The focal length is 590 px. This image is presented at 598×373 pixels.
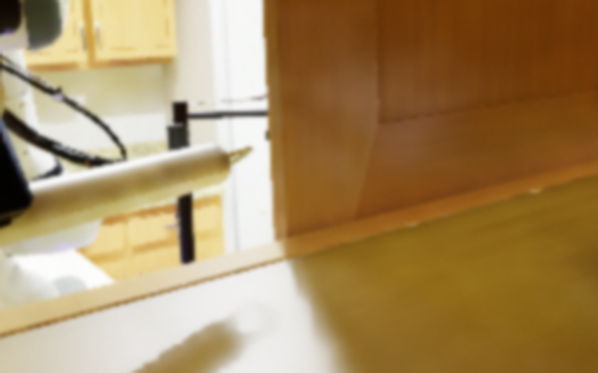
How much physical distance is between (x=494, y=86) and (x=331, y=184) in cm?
12.8

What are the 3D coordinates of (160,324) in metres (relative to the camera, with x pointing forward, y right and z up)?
(0.211, -0.049, -0.048)

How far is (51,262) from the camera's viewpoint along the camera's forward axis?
5.471 feet

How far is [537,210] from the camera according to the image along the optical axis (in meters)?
0.318

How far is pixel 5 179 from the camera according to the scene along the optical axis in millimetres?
159

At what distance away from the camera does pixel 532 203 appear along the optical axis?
329 mm

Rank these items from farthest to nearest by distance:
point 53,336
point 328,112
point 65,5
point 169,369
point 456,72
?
point 65,5 > point 456,72 > point 328,112 > point 53,336 > point 169,369

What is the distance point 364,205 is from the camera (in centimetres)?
31.3

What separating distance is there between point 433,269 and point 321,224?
6.9cm

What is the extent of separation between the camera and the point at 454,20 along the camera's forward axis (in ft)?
1.068

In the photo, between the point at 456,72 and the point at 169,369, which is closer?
the point at 169,369

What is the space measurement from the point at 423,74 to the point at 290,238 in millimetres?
117

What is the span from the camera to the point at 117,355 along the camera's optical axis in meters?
0.192

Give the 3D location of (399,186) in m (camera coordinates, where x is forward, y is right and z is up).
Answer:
(0.325, 0.054, 0.001)

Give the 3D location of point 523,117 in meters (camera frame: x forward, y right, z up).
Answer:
(0.370, 0.138, 0.043)

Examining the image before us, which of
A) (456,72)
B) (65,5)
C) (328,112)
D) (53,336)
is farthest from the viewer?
(65,5)

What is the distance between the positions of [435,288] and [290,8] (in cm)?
13.6

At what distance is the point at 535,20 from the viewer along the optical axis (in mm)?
362

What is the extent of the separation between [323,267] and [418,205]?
93 mm

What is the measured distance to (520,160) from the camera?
377 mm

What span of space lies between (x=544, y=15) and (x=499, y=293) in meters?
0.215

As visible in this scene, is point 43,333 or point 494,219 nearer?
point 43,333
